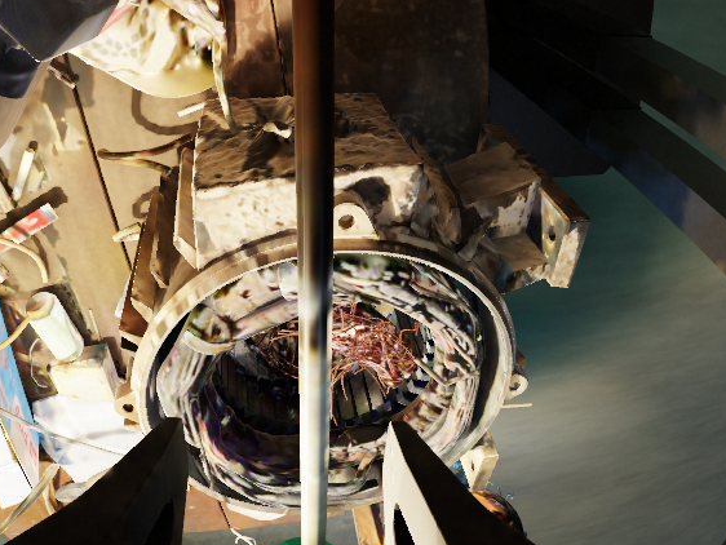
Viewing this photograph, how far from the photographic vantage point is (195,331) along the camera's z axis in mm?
343

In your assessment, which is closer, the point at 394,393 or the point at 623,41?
the point at 394,393

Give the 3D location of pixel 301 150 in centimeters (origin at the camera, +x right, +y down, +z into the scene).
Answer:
(-0.9, -1.8, 9.2)

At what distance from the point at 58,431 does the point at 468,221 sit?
1.551 feet

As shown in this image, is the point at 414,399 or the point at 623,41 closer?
the point at 414,399

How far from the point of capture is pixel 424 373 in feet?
1.481

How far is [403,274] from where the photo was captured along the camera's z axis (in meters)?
0.345

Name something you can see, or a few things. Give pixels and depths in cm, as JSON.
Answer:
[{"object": "pale green capacitor", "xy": [54, 337], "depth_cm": 48.7}, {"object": "tangled copper wires", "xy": [372, 333], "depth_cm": 44.2}]

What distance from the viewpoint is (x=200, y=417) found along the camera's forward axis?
0.385 m

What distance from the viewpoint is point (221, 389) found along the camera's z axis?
43.3 cm

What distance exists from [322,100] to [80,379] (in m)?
0.514

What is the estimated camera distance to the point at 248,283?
0.344 meters

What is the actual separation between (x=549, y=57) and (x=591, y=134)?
236 mm

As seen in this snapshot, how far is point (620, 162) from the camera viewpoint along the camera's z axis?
0.667 m

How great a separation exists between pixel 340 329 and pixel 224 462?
0.404 feet

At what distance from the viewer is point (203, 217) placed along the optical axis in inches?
12.40

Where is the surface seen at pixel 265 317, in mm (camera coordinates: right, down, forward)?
(-54, 25, 343)
